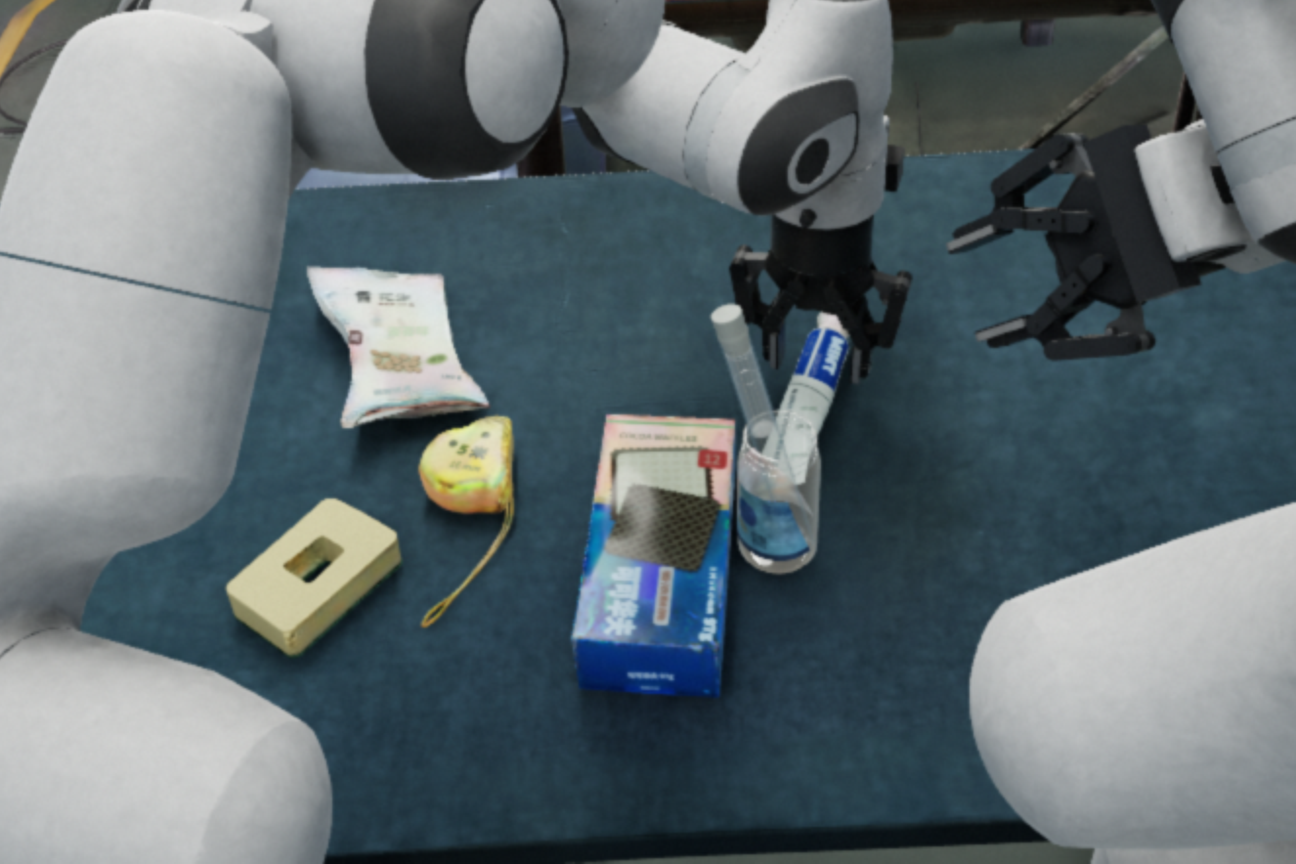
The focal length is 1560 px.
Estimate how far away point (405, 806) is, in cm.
98.7
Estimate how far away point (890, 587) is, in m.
1.10
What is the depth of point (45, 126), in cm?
58.5
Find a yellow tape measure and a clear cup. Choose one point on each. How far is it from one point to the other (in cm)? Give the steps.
Yellow tape measure: pixel (472, 456), depth ≈ 116.8 cm
Clear cup: pixel (782, 546), depth ≈ 108.7 cm
Difference in the image plane ≈ 23.1 cm
Depth difference = 116.8 - 108.7 = 8.1 cm
Distance = √(difference in the image plane² + depth difference²) = √(23.1² + 8.1²) = 24.5 cm
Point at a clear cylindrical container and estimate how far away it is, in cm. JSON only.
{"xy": [753, 393], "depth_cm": 103.6}
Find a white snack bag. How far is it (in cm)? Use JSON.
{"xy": [368, 313], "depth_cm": 129.6}
